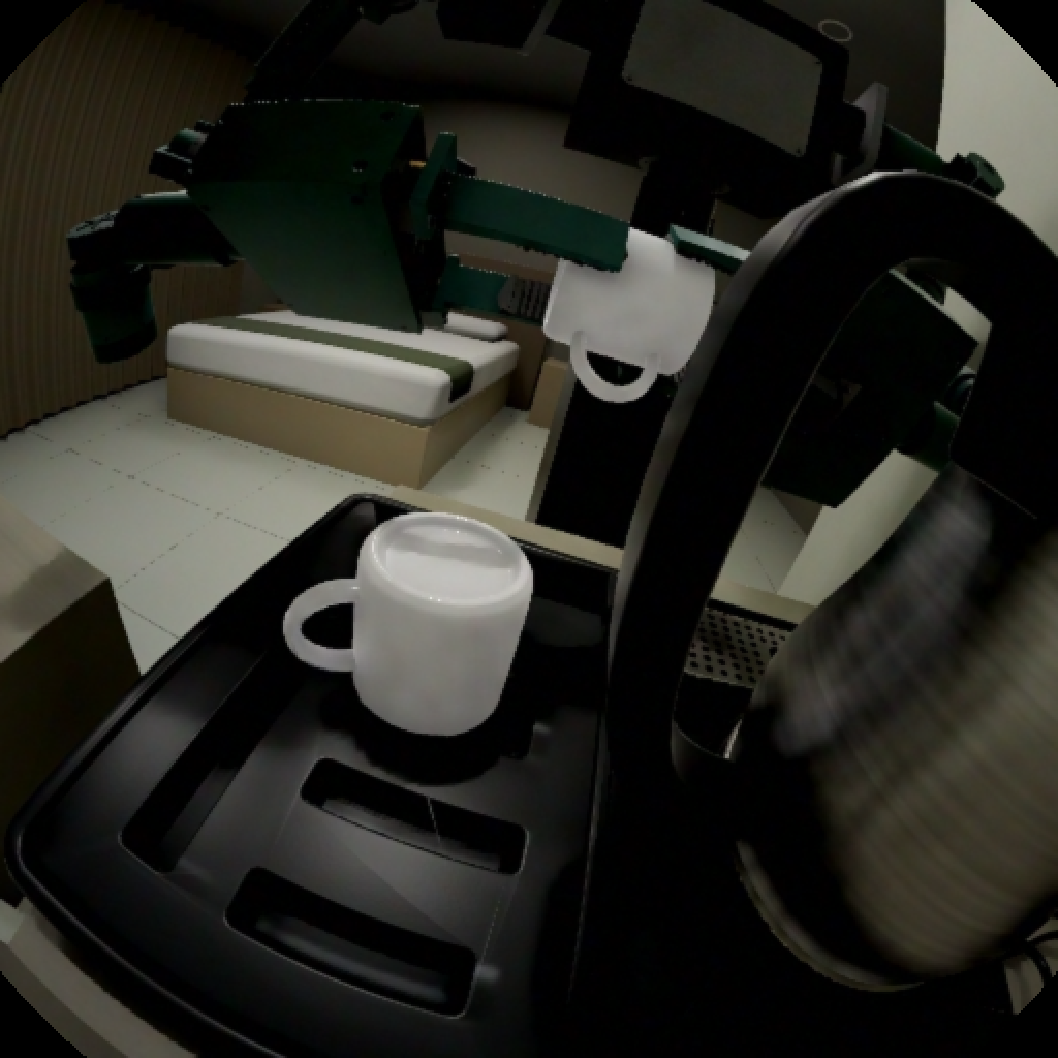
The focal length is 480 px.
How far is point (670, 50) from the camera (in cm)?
32.8
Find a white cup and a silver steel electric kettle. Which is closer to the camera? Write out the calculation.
White cup: at (434, 618), depth ≈ 14.1 cm
Silver steel electric kettle: at (883, 701), depth ≈ 8.5 cm
Depths: 8.5 < 14.1
Answer: silver steel electric kettle
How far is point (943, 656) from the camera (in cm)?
7.5
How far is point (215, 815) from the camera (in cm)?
11.1
